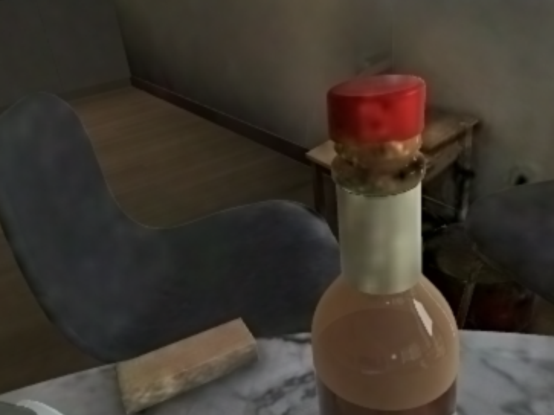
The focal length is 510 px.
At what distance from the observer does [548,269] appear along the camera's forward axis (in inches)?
32.41

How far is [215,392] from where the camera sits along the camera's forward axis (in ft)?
0.912

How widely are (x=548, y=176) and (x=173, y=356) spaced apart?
1.384m

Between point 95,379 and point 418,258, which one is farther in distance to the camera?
point 95,379

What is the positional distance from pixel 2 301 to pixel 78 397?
5.486 feet

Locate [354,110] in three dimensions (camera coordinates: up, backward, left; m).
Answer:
(0.025, -0.129, -0.019)

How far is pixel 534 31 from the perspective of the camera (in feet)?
4.241

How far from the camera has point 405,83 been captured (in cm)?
13.2

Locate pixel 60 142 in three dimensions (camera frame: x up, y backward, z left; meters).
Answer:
(0.110, -0.851, 0.368)

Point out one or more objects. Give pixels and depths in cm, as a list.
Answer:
- wooden block [164, 374]: 27.3 cm

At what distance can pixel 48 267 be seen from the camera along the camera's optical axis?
2.202ft

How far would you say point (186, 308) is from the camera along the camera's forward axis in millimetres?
852

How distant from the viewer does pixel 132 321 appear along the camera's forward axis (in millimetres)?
811

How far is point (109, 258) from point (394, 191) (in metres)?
0.857

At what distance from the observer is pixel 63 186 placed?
0.829 m

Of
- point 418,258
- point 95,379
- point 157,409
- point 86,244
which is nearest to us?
point 418,258

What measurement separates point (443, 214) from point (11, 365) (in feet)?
4.714
